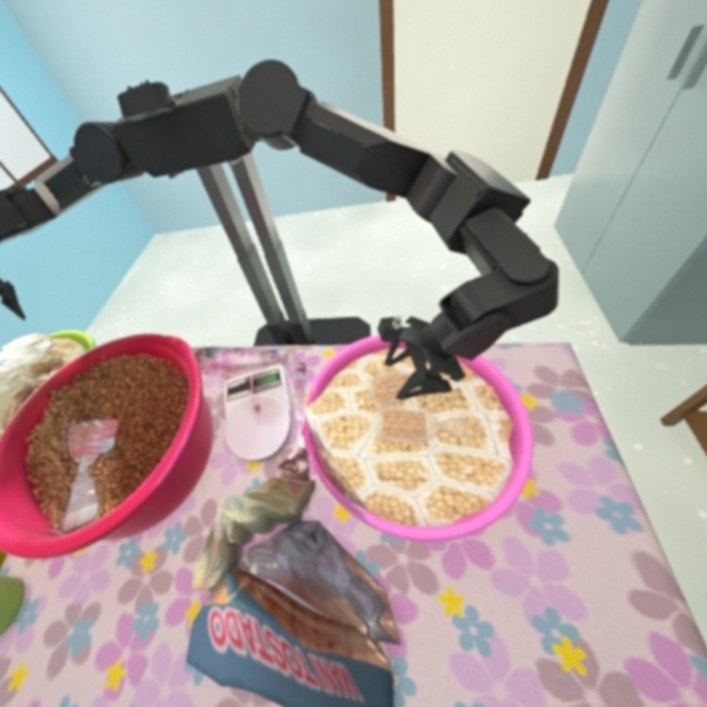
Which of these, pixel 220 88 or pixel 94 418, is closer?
pixel 220 88

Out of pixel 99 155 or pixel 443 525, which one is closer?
pixel 443 525

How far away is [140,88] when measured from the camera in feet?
1.428

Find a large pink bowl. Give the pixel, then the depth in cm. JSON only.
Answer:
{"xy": [6, 521], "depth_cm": 42.1}

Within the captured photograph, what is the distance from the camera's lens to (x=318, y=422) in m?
0.538

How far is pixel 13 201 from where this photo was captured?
0.622 meters

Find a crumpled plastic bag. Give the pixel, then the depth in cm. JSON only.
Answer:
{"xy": [321, 574], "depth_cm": 50.2}

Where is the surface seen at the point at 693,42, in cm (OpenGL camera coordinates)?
(104.0, 101.9, -123.8)

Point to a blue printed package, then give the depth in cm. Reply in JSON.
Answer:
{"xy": [236, 620], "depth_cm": 45.2}

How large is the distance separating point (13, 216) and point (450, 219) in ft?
3.322

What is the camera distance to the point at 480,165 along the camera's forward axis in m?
0.559

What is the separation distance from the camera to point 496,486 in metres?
0.525

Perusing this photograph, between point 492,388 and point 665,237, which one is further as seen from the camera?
point 665,237

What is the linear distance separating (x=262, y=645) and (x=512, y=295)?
1.825 feet

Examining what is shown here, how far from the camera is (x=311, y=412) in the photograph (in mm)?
546

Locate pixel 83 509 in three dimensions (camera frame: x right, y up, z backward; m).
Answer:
(-0.498, -0.281, -0.506)

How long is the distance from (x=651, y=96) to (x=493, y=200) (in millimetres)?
1496

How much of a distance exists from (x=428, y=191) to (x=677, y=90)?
1.356 m

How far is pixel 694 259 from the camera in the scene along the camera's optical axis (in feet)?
4.442

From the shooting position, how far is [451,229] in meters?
0.529
